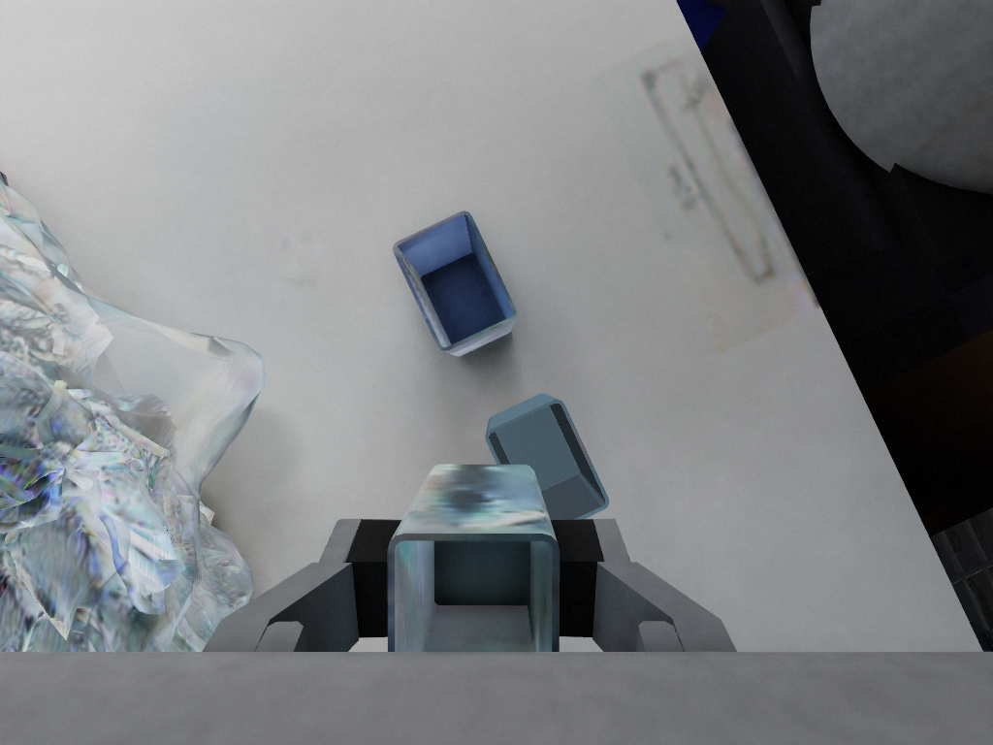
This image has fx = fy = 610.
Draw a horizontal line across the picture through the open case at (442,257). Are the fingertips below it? Yes.
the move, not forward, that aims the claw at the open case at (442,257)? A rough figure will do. Left: 0.02 meters and up: 0.04 meters.
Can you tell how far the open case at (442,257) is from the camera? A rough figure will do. 0.26 meters.
